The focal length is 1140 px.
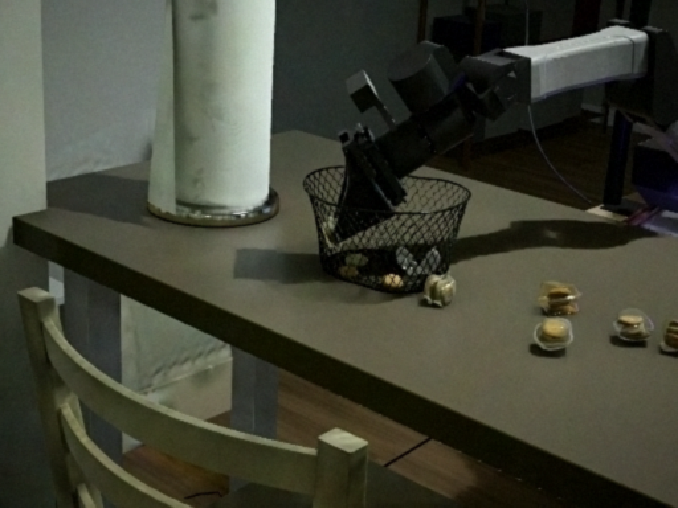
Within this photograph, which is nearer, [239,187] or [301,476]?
[301,476]

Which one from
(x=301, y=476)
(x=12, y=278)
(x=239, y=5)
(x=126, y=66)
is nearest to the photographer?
(x=301, y=476)

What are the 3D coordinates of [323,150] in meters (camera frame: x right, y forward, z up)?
(-0.025, 1.901, 0.173)

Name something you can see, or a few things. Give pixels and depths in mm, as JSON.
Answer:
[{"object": "pale wooden chair", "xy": [164, 427], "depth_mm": 989}, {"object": "white paper towel roll", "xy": [213, 37], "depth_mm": 1435}, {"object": "black mesh basket", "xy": [330, 262], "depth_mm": 1350}]

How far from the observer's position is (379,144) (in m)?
1.323

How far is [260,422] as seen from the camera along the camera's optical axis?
2013mm

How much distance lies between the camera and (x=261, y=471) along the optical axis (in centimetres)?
95.1

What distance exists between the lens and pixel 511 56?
1354 mm

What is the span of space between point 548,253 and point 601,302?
16.4 cm

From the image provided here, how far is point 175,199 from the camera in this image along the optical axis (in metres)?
1.534

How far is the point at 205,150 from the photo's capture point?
4.878 feet

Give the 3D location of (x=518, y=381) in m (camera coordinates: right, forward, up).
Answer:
(0.176, 1.123, -0.125)

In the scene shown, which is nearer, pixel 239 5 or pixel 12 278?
pixel 239 5

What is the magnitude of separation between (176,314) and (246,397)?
0.712m

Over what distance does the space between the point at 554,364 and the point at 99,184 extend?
2.553 feet

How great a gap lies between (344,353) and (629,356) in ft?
0.980

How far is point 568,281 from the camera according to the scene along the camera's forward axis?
1390 mm

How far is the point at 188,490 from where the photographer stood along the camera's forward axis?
258.3cm
